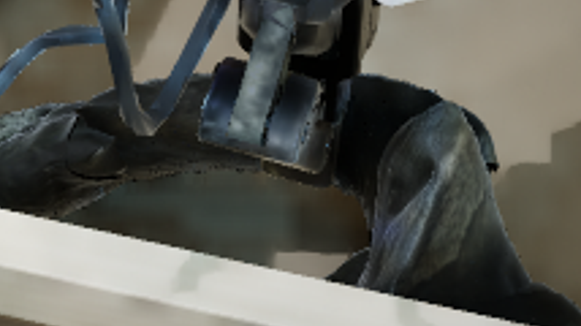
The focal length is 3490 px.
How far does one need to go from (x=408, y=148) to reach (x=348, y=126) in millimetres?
35

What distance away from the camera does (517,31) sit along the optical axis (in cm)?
111.5

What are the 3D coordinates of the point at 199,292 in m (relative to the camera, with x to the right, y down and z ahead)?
(-0.023, 0.033, 0.894)

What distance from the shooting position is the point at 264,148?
0.915m

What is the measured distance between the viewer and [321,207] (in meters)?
1.066

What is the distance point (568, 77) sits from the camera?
109.9 cm

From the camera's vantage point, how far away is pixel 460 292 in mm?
966

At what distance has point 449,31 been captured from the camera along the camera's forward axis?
1.117 metres

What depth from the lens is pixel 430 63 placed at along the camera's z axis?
110.7 cm

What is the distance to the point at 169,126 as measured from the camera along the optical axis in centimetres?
100.5

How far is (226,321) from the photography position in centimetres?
89.0

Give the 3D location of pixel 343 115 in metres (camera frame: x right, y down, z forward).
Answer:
(0.015, -0.013, 0.981)

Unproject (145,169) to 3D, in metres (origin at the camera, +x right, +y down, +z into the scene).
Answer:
(-0.043, 0.002, 1.029)
